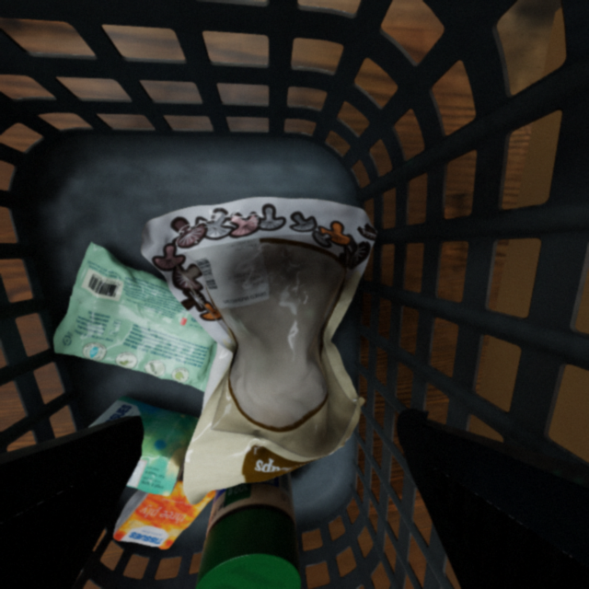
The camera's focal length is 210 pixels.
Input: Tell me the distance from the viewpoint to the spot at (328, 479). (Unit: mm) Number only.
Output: 233
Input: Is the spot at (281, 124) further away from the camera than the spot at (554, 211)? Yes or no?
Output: yes
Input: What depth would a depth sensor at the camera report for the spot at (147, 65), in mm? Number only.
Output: 92
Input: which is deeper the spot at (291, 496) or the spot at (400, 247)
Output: spot at (291, 496)
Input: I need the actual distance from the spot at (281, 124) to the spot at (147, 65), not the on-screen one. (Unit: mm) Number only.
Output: 69
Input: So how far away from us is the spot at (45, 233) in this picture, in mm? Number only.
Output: 149
